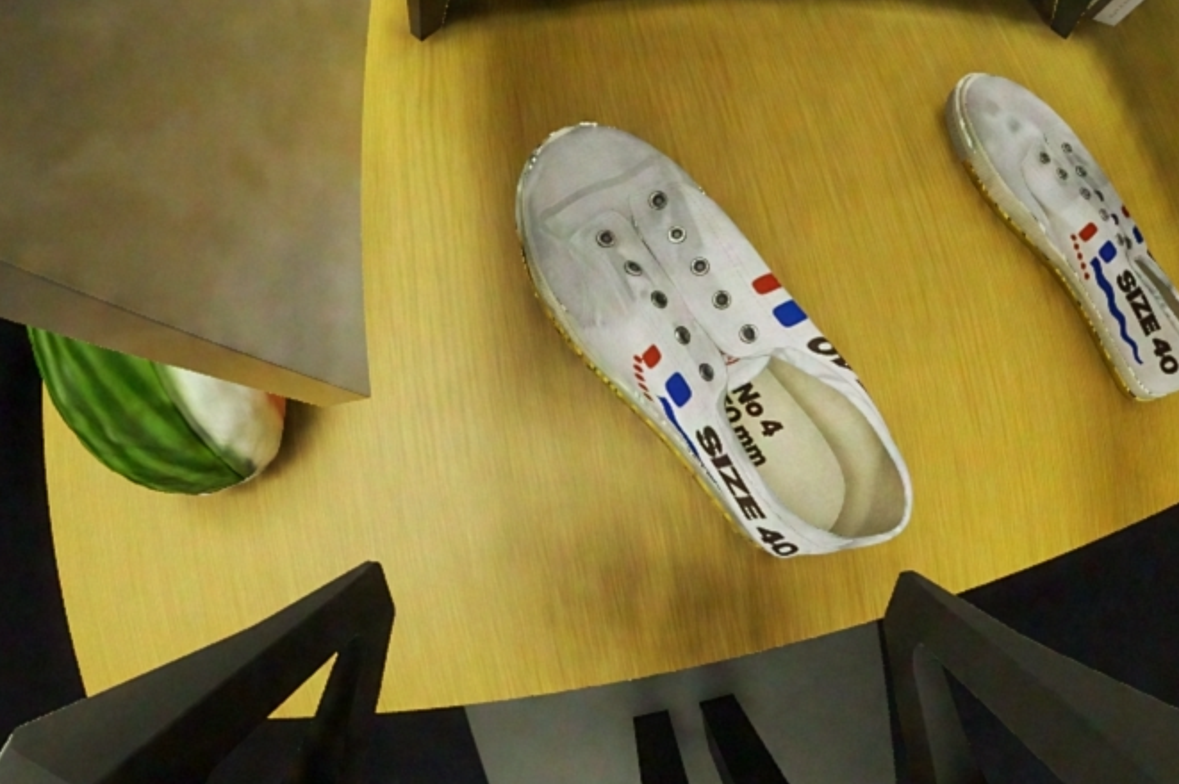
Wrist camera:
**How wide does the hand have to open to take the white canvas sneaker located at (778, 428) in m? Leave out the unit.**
0.089

